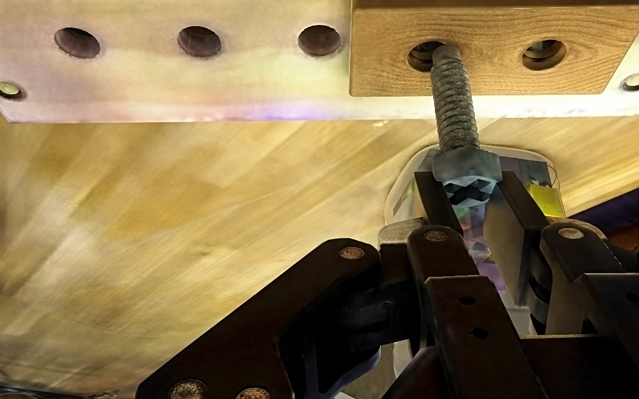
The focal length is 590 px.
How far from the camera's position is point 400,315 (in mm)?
127

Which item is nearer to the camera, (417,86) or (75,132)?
(417,86)

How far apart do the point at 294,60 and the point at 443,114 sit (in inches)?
2.36

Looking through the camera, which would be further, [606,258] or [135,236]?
[135,236]

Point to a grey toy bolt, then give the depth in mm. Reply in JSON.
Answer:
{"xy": [456, 115], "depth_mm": 170}

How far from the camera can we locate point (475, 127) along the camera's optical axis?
0.171 meters

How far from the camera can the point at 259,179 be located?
50.0cm

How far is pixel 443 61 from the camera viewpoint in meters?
0.181

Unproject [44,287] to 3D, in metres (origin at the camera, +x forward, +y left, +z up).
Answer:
(0.710, 0.328, -0.105)

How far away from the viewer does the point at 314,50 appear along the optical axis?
8.05 inches

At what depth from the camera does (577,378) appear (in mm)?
90

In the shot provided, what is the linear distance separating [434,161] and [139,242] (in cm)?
49.3

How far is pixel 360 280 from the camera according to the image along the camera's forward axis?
0.118 metres

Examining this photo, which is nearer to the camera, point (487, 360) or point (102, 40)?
point (487, 360)

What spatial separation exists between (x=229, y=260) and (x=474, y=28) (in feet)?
1.641

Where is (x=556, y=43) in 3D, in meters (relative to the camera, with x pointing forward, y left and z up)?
(0.196, -0.078, 0.052)

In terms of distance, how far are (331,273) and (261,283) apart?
0.593 meters

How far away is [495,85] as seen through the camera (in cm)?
20.2
